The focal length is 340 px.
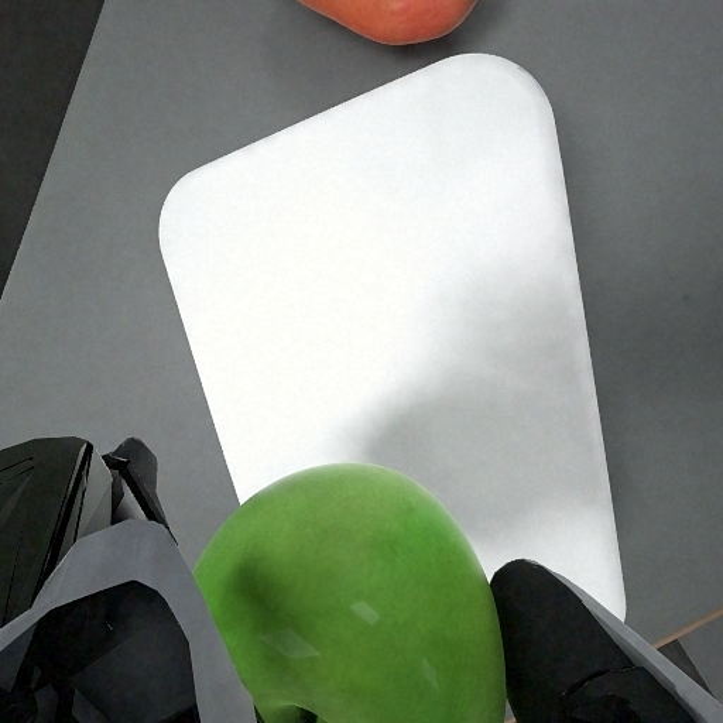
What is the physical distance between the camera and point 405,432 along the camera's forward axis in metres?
0.155

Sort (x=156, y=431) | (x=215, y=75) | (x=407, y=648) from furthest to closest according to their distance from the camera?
(x=156, y=431), (x=215, y=75), (x=407, y=648)

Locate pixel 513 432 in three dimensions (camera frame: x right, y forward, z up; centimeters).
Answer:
(6.3, 14.2, -2.9)

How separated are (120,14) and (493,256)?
329 millimetres

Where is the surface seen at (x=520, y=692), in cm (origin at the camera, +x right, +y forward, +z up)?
(3.2, 6.9, -6.6)

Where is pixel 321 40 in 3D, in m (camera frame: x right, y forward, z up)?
(-0.025, 0.218, 0.203)

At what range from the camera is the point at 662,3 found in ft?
0.572

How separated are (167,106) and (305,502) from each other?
30.9cm

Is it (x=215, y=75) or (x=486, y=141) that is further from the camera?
(x=215, y=75)

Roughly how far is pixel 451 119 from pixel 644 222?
0.473 feet

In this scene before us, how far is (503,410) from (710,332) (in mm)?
155

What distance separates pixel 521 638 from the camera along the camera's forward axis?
72 mm

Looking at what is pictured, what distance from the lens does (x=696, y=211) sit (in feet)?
0.614

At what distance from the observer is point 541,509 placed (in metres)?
0.146

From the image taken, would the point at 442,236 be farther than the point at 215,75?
No

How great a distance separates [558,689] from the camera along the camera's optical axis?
6.2cm

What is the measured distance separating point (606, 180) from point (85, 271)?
39.8cm

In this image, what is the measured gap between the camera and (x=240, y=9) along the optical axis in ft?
0.744

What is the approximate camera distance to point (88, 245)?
297mm

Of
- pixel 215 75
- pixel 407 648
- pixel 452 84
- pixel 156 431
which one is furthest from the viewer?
pixel 156 431

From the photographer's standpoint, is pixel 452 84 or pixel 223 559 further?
pixel 452 84

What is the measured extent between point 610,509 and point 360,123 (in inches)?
7.27

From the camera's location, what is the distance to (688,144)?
18.2 centimetres
